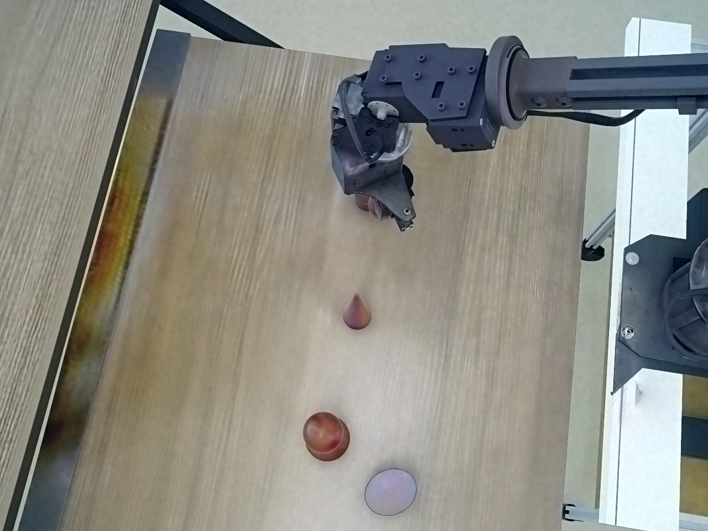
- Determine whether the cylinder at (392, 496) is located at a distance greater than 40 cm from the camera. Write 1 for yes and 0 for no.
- 1
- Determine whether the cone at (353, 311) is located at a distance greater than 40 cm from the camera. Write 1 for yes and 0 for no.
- 1
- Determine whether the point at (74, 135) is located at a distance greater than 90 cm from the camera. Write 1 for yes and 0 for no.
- 0
